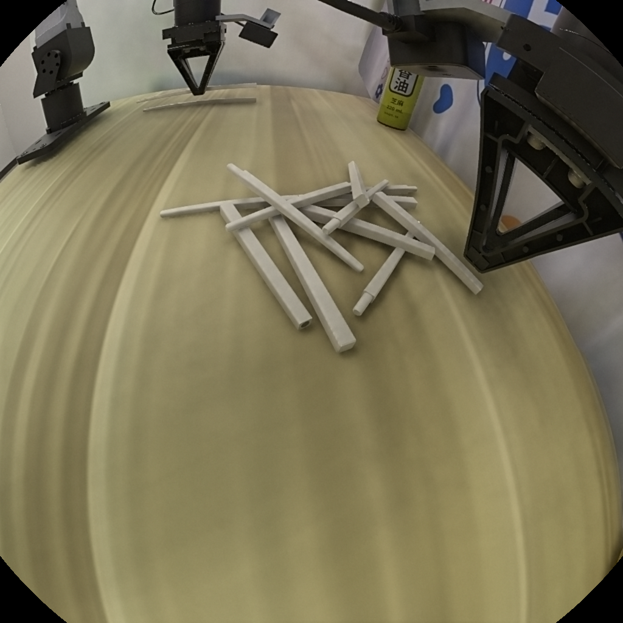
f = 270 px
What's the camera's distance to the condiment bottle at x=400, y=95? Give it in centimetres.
roughly 26.1 cm
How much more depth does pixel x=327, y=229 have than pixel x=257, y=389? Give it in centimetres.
roughly 3.1 cm
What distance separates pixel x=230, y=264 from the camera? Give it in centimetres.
roughly 12.3 cm
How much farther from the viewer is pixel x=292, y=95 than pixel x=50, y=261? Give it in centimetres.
roughly 24.8 cm
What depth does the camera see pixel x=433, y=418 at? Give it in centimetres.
roughly 9.5 cm
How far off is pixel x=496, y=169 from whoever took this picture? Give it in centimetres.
roughly 7.7 cm
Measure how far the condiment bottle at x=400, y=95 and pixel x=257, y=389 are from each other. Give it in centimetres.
roughly 37.5 cm
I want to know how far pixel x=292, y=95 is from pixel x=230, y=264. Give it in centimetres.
roughly 40.9 cm
